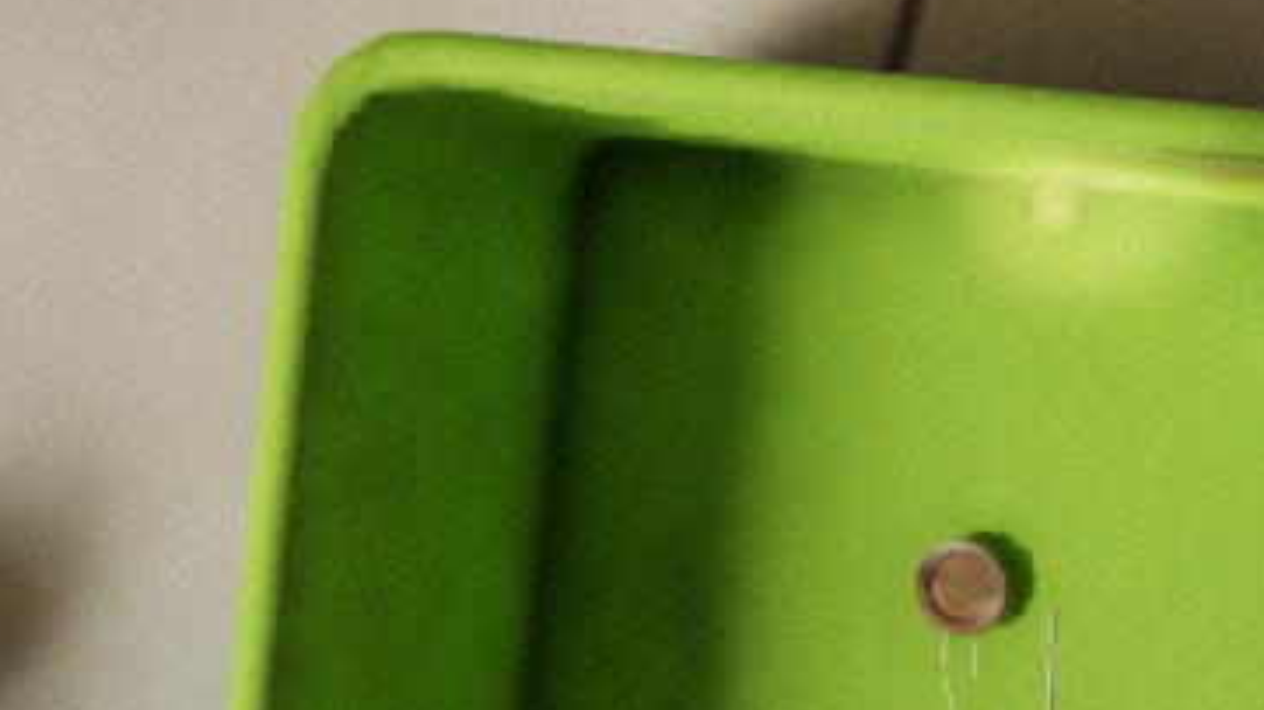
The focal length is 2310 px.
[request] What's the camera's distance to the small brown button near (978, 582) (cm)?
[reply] 25.9 centimeters.
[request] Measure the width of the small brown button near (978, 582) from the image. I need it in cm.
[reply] 1.1 centimeters.
